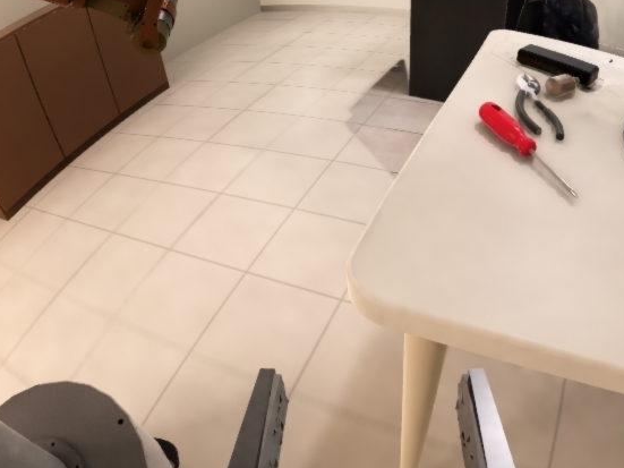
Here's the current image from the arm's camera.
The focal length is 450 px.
Seen from the camera, the point at (151, 42) lies at a depth of 0.664 m.
The pliers near (526, 86) sit 0.636 m from the camera.
Relative to the camera, the red screwdriver near (505, 133) sits at a depth of 0.517 m.
From the camera, the point at (54, 417) is more distant than the black flat case near (582, 70) by 0.143 m.
The scene depth at the point at (266, 461) is 0.102 m.
